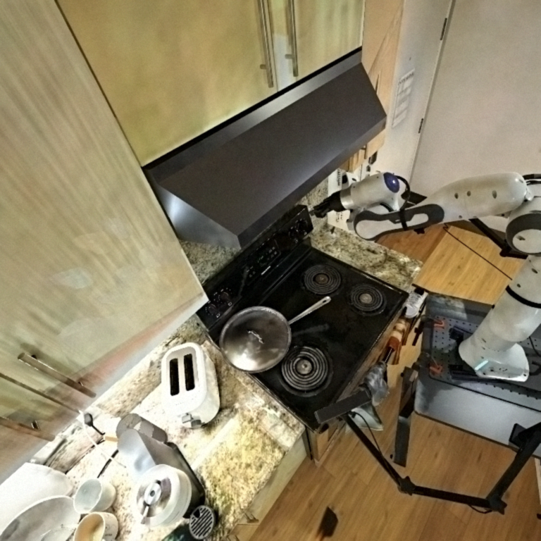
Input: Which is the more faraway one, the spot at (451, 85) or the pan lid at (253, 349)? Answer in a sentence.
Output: My answer is the spot at (451, 85).
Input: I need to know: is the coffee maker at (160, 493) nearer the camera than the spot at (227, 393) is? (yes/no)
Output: Yes
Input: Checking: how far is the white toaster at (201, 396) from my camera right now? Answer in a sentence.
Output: It's 1.045 m away.
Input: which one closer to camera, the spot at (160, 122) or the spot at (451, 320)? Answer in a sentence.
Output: The spot at (160, 122) is closer.
